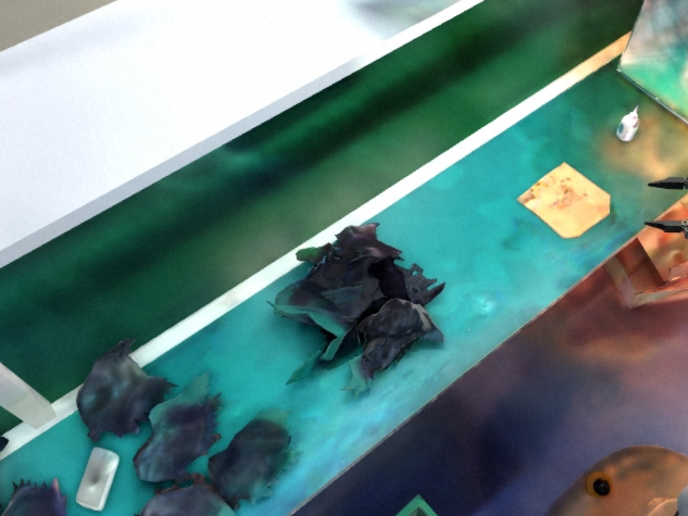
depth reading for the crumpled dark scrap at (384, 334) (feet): 4.0
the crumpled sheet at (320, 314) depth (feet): 4.0
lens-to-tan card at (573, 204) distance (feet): 4.6
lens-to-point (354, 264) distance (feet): 4.2
